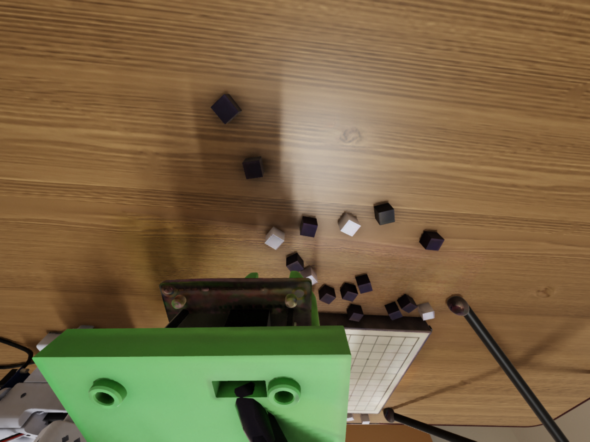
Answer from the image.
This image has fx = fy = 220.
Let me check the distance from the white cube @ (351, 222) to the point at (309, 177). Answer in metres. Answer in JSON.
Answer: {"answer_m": 0.04}
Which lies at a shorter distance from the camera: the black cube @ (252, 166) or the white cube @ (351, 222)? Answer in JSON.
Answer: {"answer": "black cube"}
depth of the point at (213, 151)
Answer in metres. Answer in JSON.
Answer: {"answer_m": 0.14}
